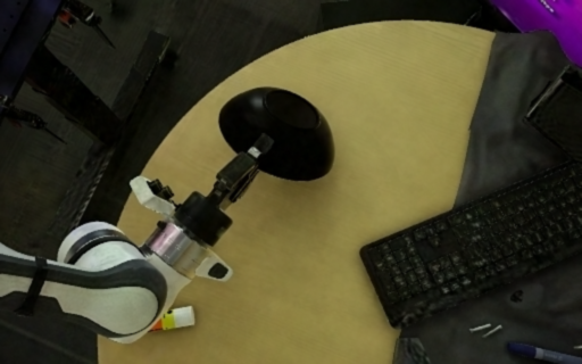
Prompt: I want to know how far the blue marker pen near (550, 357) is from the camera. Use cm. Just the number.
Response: 96.8

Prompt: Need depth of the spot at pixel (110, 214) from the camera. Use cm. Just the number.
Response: 174.7

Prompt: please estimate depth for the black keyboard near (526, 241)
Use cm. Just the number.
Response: 99.1

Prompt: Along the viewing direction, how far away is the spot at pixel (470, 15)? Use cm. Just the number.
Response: 134.4

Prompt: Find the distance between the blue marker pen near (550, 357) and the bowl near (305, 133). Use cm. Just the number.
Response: 53.0

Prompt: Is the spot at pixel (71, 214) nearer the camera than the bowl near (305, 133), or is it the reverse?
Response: bowl near (305, 133)

